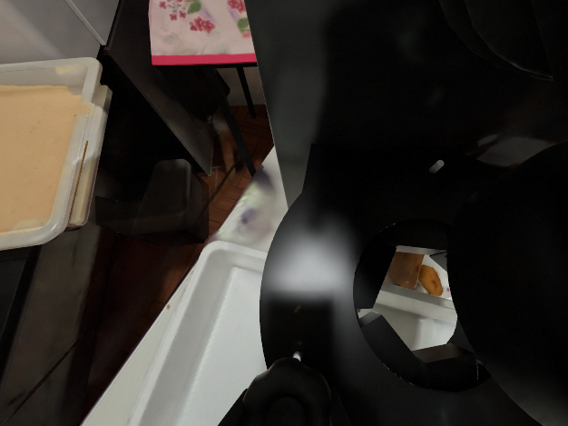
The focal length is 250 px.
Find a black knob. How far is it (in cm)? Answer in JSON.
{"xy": [298, 393], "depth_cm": 9.3}
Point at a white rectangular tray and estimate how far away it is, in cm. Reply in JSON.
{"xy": [75, 195], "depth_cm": 39.5}
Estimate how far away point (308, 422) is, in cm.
9.1
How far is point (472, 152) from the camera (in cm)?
19.9
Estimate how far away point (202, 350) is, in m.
0.363
